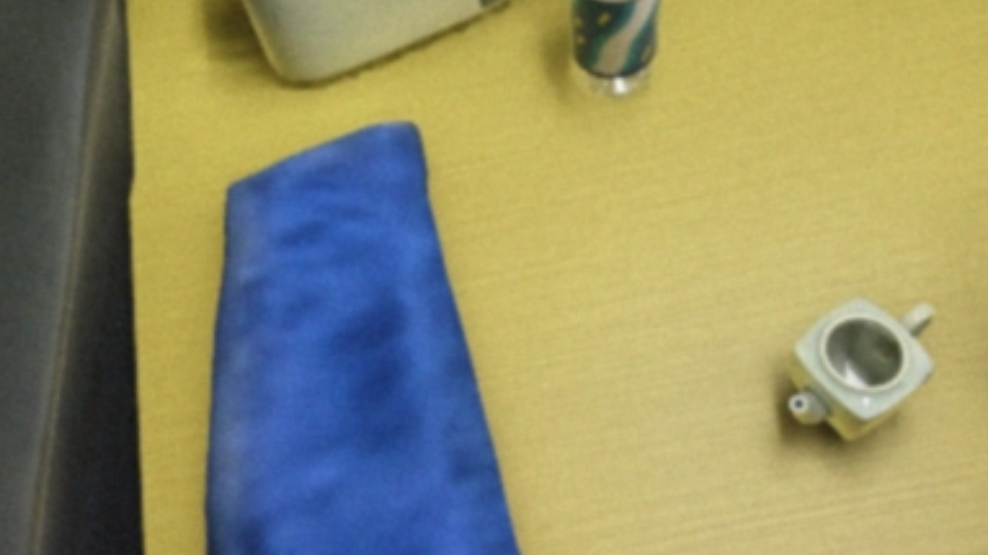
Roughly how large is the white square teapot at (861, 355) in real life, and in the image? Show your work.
Real size: about 8.0 cm
Edge pixels: (858, 436), (864, 297)
Size in the image = sqrt((864 - 858)^2 + (436 - 297)^2) = 139 px
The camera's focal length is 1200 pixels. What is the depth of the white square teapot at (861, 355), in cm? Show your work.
Depth = focal length * real size / size in the image = 1200 * 8.0 / 139 = 69.1 cm
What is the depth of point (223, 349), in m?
0.819
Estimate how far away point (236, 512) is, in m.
0.761
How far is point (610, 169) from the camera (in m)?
0.864
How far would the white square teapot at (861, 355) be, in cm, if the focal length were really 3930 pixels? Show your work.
Depth = focal length * real size / size in the image = 3930 * 8.0 / 139 = 226.2 cm
